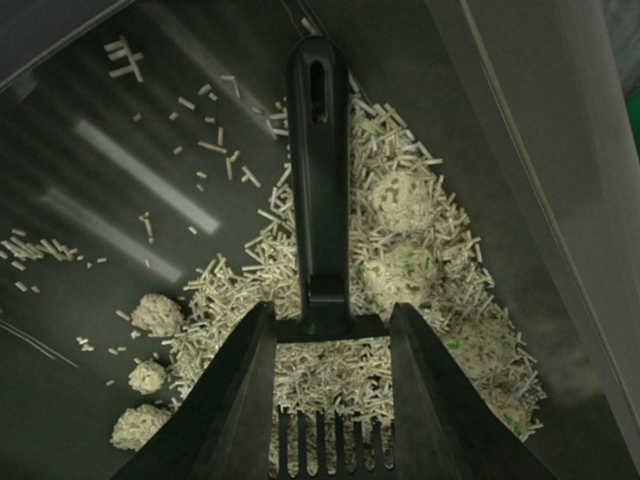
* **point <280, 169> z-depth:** 11 centimetres
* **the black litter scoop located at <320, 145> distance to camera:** 9 centimetres
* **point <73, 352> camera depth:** 16 centimetres
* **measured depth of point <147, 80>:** 10 centimetres
